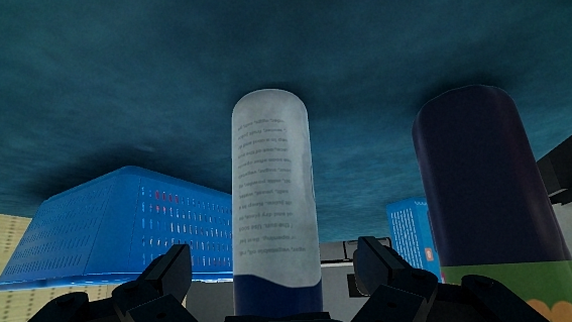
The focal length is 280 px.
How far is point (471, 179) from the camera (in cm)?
15.5
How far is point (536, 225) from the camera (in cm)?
14.0
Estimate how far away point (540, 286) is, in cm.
13.1
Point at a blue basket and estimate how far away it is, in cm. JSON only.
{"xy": [100, 252], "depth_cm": 22.0}
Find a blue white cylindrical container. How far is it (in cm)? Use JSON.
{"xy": [280, 287], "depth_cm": 13.4}
